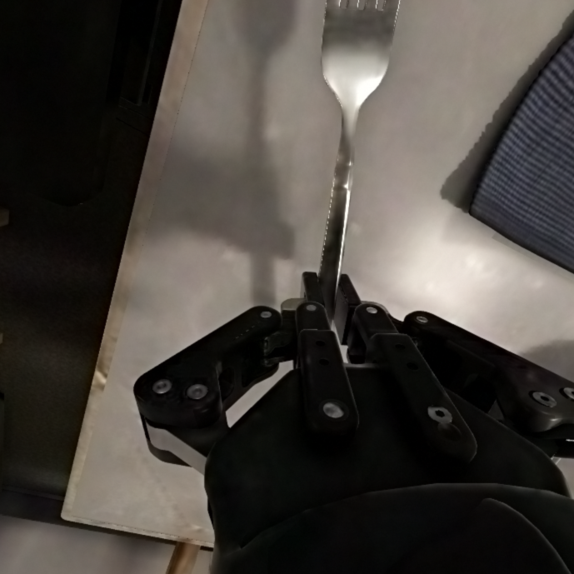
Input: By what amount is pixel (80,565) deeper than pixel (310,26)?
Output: 109.1 centimetres
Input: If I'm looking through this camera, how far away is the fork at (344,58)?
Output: 12.1 centimetres
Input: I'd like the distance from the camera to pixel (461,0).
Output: 15.5 centimetres
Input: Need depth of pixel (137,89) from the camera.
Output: 71.8 centimetres
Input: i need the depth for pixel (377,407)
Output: 7.9 centimetres
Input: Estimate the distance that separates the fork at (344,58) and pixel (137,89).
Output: 77.2 centimetres
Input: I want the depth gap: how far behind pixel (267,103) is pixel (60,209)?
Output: 73.7 centimetres
